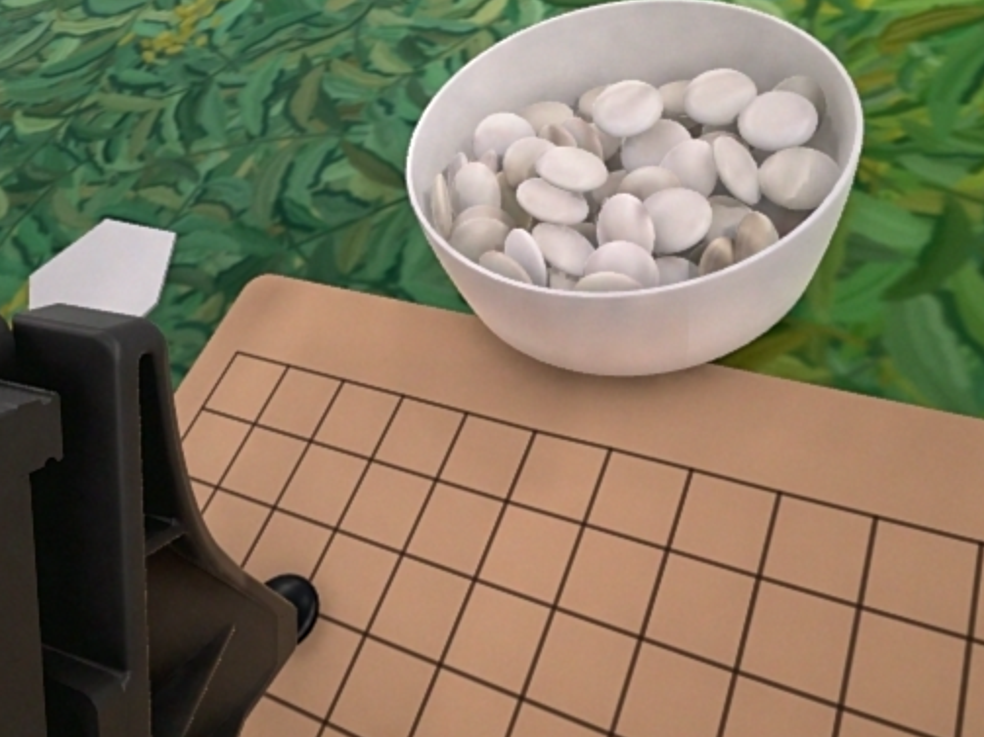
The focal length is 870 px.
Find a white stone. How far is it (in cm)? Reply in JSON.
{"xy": [628, 114], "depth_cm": 26.8}
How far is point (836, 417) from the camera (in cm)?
23.6
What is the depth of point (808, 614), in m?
0.208
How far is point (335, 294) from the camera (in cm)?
31.3
